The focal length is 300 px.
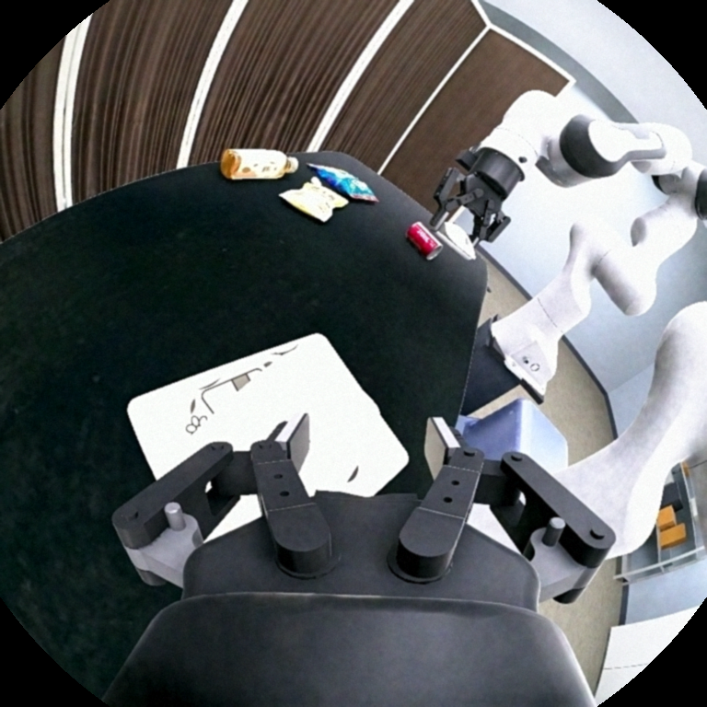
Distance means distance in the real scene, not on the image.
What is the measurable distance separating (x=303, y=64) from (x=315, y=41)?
0.361 ft

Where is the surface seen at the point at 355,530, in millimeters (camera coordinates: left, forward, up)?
(-1, 65, -44)

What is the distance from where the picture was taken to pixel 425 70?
3.028 feet

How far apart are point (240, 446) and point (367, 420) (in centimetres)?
13.1

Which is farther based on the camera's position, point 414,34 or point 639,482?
point 414,34

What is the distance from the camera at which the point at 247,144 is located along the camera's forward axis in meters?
0.969

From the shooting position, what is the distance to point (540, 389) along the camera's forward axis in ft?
2.052

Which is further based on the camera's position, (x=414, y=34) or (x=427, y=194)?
(x=427, y=194)

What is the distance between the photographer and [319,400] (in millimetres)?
278

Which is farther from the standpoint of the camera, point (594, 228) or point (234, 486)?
point (594, 228)

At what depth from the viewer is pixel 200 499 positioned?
80mm

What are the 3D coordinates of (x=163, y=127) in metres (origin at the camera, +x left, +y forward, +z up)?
(0.688, 0.688, 0.817)

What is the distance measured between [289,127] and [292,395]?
1.218 metres

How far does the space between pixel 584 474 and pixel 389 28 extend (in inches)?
55.87

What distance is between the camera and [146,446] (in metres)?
0.214

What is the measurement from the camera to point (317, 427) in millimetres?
261

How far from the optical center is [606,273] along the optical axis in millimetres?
420
